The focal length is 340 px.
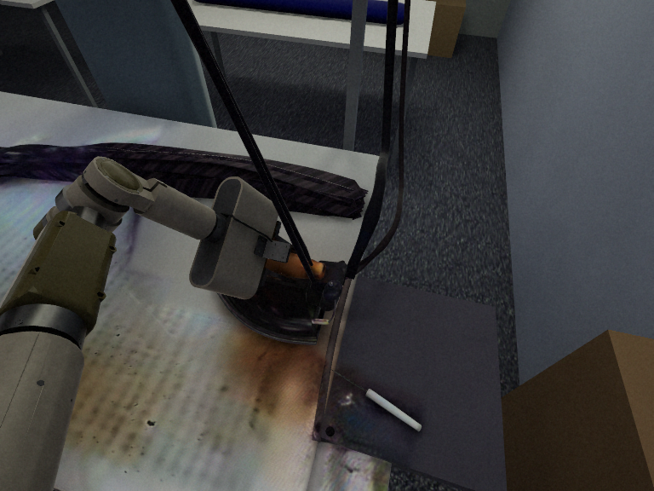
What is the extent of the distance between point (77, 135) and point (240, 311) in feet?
2.646

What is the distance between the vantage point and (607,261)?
110.3 centimetres

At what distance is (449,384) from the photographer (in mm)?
582

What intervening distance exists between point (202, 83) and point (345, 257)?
0.789 metres

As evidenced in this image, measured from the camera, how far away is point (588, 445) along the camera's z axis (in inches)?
29.94

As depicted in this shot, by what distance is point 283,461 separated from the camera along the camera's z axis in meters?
0.505

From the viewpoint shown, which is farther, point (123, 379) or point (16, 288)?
point (123, 379)

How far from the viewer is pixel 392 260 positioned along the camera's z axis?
6.220 ft

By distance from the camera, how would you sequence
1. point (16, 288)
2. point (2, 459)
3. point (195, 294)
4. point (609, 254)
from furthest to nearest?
point (609, 254) → point (195, 294) → point (16, 288) → point (2, 459)

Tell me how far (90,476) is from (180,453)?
12.2 centimetres

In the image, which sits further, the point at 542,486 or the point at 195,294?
the point at 542,486

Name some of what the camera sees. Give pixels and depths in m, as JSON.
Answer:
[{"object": "dark clothes iron", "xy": [281, 314], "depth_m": 0.607}]

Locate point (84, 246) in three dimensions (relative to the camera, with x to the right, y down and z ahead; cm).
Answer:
(-19.0, 0.1, 26.9)

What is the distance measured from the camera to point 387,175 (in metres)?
2.353

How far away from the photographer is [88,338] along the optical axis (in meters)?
0.616

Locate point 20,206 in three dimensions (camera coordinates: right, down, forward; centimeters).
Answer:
(-72.9, -9.2, 81.8)

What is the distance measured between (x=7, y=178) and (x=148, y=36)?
516mm

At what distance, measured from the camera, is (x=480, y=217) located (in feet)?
6.942
